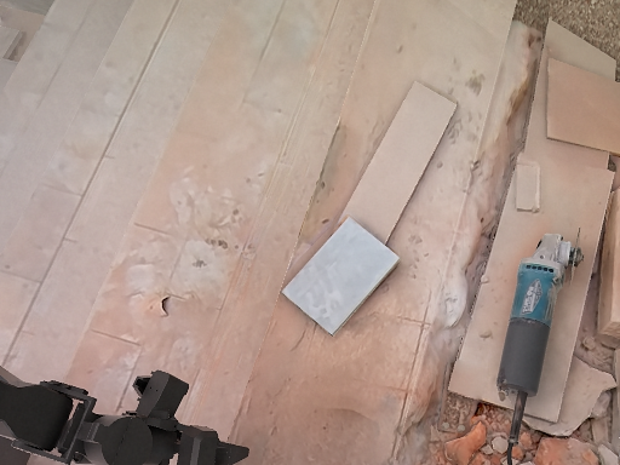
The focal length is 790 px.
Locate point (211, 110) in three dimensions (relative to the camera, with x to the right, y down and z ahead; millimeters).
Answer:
(-186, -230, 1485)

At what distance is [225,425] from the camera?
124.2cm

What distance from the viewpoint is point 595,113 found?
132.3 centimetres

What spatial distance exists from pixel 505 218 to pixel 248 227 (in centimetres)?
43.9

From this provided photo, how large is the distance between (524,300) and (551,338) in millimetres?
80

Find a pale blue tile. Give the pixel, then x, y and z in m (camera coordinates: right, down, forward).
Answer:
(339, 287), at (0.044, 0.081, 1.153)

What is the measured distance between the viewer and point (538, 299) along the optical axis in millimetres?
1133

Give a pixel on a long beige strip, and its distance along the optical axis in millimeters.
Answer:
(366, 208), 1209 millimeters

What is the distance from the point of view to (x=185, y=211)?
55.06 inches

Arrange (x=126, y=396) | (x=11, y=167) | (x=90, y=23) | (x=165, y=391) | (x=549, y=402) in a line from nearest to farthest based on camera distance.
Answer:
(x=165, y=391) < (x=549, y=402) < (x=126, y=396) < (x=11, y=167) < (x=90, y=23)

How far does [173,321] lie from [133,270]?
0.12 m

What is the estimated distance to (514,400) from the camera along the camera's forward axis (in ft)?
3.72

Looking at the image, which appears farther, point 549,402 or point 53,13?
point 53,13

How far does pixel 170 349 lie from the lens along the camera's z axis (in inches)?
50.97

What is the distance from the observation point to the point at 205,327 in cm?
130.9

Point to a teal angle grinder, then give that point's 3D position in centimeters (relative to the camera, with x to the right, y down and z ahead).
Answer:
(523, 352), at (30.0, 16.9, 110.2)

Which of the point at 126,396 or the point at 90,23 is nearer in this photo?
the point at 126,396

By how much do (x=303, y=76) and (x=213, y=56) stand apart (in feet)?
0.60

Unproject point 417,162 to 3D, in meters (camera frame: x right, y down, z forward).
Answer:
(0.169, -0.110, 1.238)

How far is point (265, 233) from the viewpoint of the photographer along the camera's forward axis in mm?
1378
